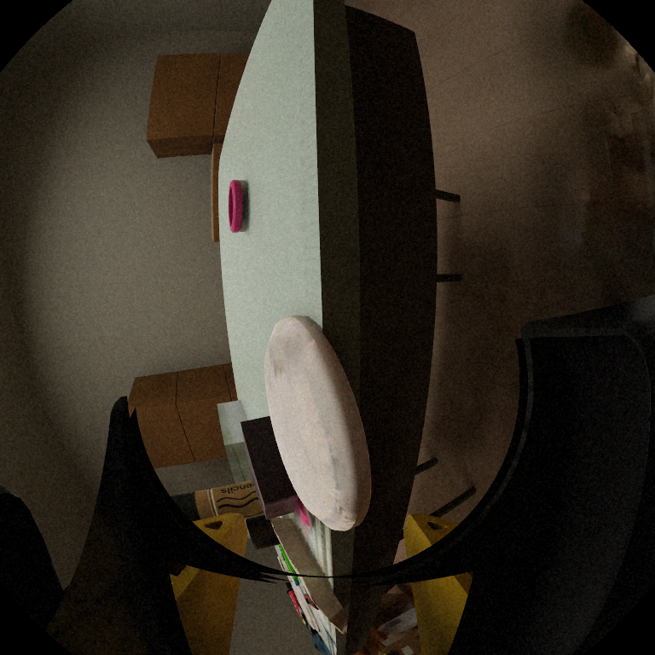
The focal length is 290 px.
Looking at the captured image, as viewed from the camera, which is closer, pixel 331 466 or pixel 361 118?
pixel 331 466

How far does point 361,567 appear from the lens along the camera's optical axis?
0.231 metres

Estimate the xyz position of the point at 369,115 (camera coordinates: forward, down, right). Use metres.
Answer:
(0.129, -0.119, 0.024)

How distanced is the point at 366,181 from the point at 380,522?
0.269 meters

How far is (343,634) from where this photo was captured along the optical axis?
24.6cm

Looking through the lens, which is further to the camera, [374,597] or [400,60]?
[374,597]

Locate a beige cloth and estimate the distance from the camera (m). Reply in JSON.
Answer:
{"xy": [298, 556], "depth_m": 0.218}

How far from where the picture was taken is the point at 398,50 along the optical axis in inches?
4.84

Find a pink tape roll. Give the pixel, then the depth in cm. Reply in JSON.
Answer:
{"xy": [240, 199], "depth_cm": 23.3}

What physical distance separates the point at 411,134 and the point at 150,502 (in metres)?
0.193

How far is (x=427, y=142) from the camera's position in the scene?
0.485 ft

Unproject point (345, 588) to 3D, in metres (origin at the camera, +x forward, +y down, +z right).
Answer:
(0.189, 0.246, 0.017)

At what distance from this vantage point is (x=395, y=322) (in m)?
0.166

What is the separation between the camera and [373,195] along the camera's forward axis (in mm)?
141

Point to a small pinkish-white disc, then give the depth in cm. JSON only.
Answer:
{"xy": [301, 368], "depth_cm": 10.8}

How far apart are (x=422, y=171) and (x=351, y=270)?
0.093 meters

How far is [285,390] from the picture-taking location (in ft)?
0.420

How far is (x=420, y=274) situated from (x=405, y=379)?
68mm

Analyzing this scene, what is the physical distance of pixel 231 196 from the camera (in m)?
0.265

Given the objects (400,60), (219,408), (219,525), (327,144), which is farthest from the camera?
(219,408)
